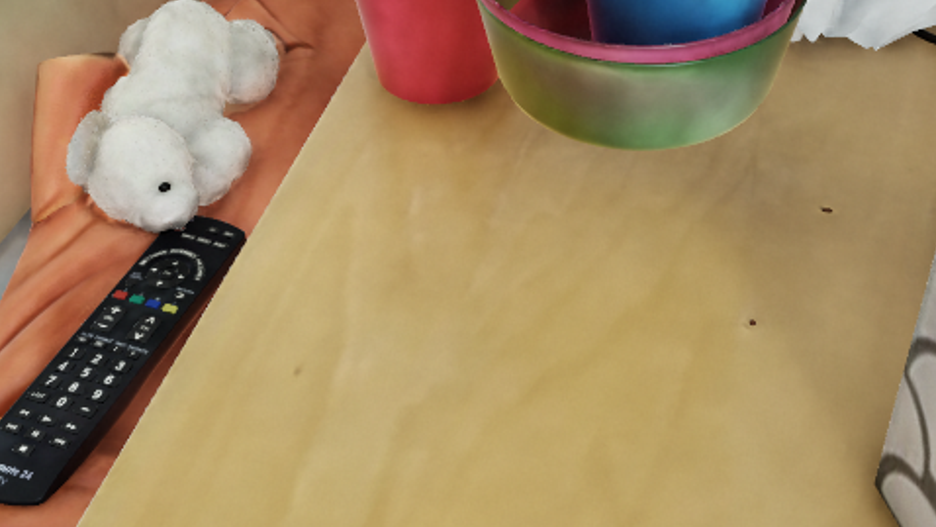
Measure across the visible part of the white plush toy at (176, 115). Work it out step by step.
Physical span ≈ 9.4 cm
Endpoints: (113, 85), (250, 152)
Span in pixels = √((250 − 113)² + (152 − 85)²) = 153 px
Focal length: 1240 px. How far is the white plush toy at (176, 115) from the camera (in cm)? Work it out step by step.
Depth = focal length × physical span ÷ span in pixels = 1240 × 9.4 ÷ 153 = 76.2 cm
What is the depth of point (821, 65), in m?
0.58
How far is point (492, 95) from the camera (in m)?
0.55
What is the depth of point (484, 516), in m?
0.38
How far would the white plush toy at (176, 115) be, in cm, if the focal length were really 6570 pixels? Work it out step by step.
Depth = focal length × physical span ÷ span in pixels = 6570 × 9.4 ÷ 153 = 403.6 cm
